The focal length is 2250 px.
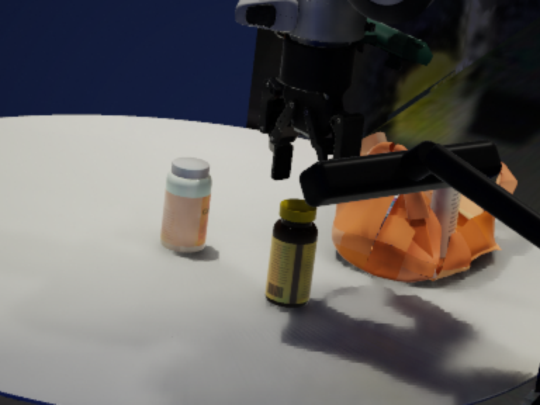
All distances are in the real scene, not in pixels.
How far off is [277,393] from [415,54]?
0.384 metres

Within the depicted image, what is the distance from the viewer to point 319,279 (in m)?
2.457

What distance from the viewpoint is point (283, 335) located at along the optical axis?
2299mm

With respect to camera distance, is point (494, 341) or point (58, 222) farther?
point (58, 222)

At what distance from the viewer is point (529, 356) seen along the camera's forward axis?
7.612 feet

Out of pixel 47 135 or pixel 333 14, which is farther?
pixel 47 135

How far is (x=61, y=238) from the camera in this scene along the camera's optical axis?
97.81 inches

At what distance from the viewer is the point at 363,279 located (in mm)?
2472

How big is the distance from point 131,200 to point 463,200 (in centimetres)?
39.0

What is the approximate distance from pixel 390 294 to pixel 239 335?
0.735 feet

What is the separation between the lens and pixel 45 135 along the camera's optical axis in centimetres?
280.9

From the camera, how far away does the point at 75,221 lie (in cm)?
253.9

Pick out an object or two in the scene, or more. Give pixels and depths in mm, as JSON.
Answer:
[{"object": "bottle", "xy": [284, 287], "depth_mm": 2356}]

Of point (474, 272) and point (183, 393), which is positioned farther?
point (474, 272)

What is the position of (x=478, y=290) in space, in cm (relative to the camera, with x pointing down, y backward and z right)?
(9.7, -248.0, 23.0)

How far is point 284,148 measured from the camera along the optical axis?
235.9 cm

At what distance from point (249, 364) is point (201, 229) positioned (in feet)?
0.975

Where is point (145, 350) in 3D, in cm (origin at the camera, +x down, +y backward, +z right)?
(14.7, -222.3, -12.3)
